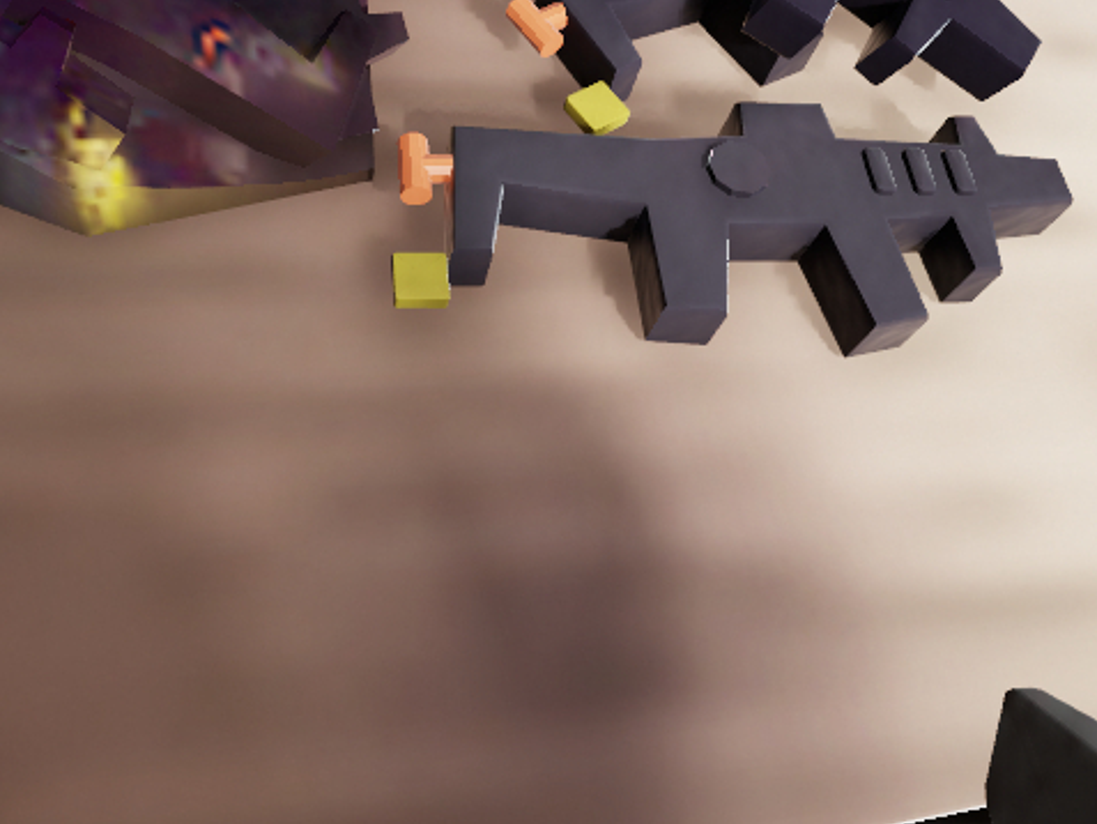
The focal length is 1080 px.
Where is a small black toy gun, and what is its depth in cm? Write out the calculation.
Pixel: (870, 189)
Endpoints: (402, 199), (998, 243)
Apparent size = √((998 − 402)² + (243 − 199)²) = 598 px
Actual size ≈ 9.3 cm
Depth = focal length × actual size ÷ apparent size = 1080 × 9.3 ÷ 598 = 16.8 cm
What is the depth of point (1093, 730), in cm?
9.1
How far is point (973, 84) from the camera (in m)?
0.19
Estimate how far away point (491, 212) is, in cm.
15.8
